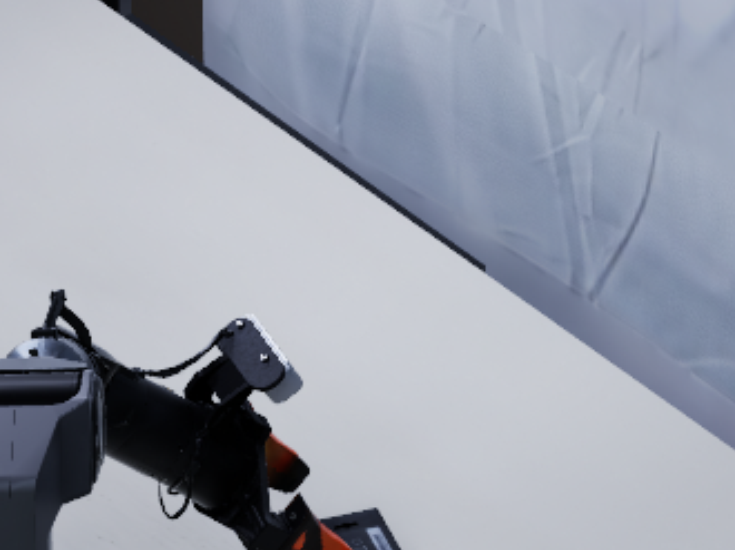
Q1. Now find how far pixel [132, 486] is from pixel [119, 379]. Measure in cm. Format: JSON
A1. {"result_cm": 26}

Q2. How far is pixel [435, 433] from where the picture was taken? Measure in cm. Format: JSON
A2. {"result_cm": 421}

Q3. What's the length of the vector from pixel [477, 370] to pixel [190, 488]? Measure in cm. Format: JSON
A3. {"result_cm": 38}

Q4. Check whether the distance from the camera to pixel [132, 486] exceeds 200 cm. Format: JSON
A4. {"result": true}

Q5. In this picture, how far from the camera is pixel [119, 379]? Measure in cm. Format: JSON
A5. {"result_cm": 392}

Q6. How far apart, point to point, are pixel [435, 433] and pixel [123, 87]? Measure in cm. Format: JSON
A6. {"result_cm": 50}

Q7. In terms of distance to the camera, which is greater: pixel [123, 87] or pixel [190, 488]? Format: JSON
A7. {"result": "pixel [123, 87]"}

